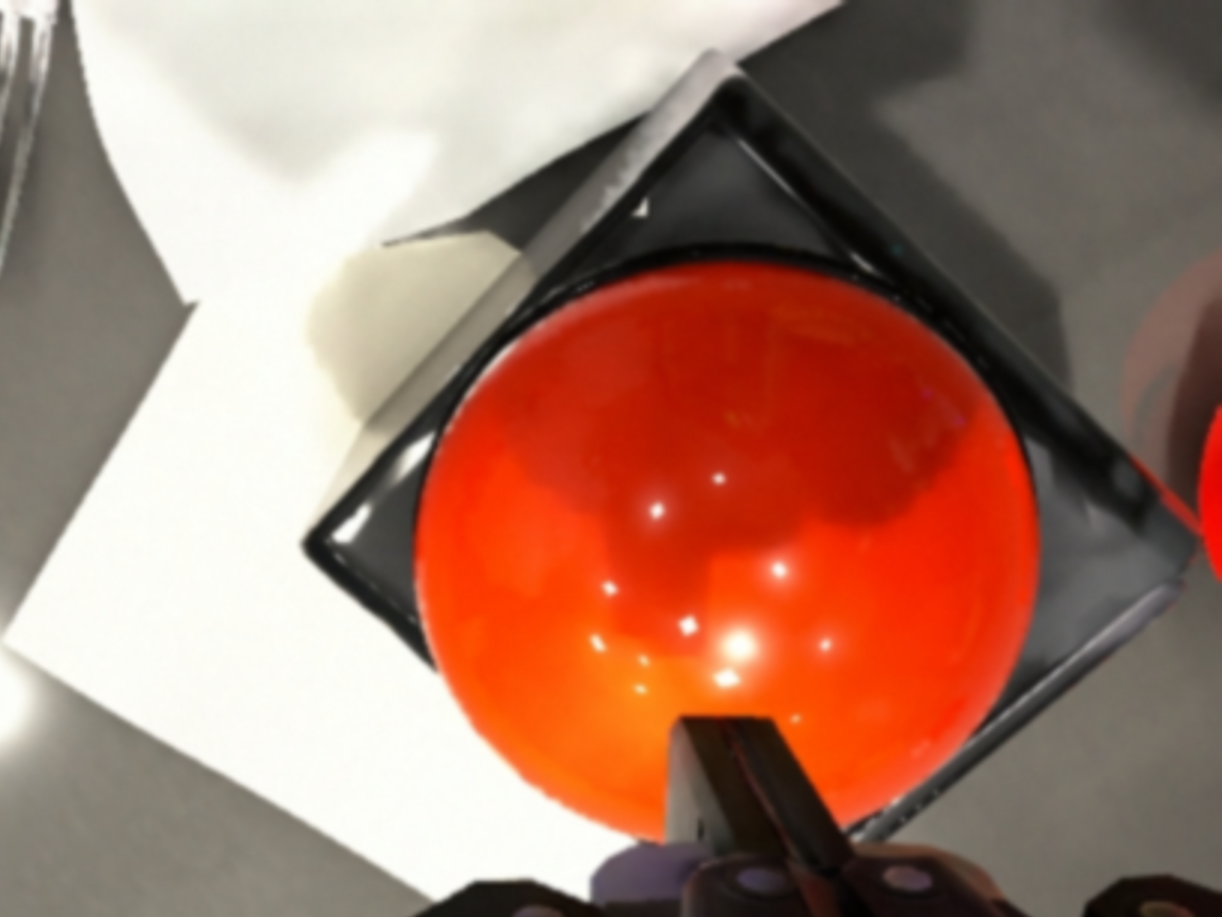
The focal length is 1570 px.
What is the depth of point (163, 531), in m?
0.333
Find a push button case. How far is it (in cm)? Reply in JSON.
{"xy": [741, 534], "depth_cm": 20.2}
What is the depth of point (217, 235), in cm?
30.9
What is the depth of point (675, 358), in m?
0.208
